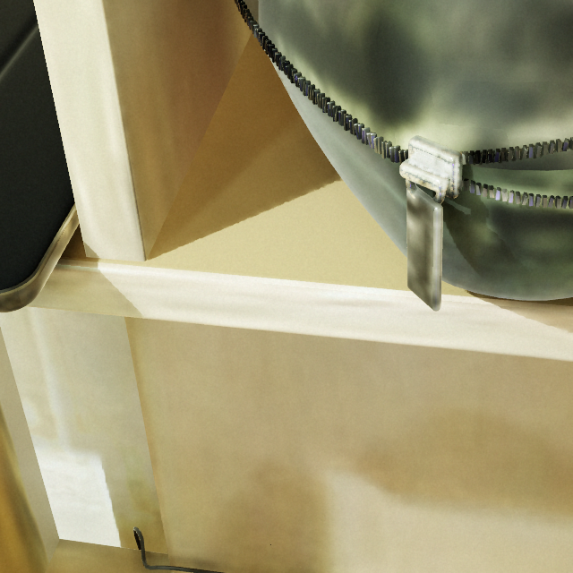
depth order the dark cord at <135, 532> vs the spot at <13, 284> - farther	The dark cord at <135, 532>.
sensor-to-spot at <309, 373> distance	65 cm.
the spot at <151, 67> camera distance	30 cm.
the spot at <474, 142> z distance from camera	21 cm.
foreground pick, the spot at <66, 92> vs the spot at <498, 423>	The spot at <66, 92>.
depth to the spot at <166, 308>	31 cm.
